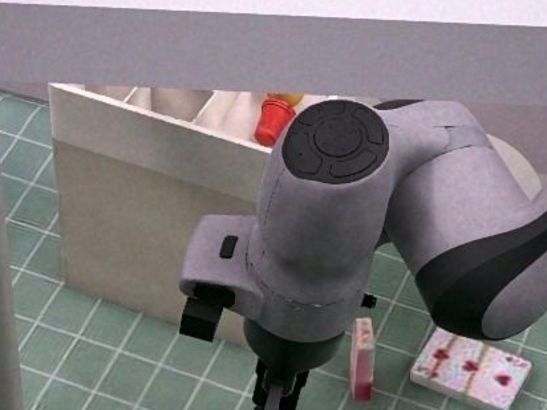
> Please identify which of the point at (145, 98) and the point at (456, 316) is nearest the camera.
point at (456, 316)
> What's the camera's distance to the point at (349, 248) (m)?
1.48
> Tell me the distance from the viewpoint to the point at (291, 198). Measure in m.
1.45
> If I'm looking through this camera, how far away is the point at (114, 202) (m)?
1.80
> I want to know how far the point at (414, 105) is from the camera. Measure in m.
1.52
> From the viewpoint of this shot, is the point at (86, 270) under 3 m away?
Yes
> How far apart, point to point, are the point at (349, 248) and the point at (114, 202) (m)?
0.37
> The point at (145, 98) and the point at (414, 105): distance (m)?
0.31
